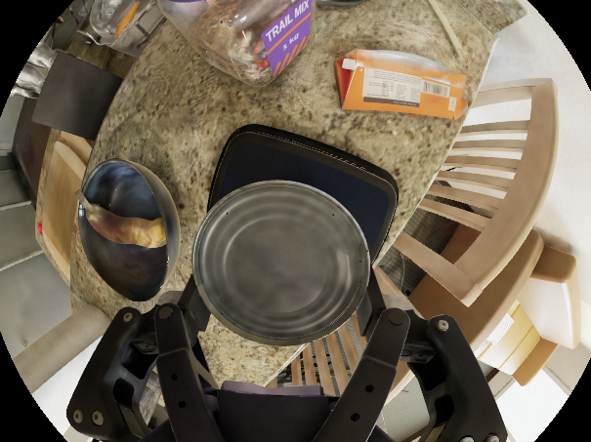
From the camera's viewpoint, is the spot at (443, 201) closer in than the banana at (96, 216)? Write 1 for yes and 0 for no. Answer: 0
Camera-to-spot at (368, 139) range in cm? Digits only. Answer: 24.5
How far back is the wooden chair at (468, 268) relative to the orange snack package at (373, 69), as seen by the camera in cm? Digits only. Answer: 3.2
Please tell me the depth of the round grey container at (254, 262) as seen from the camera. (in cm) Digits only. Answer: 8.8
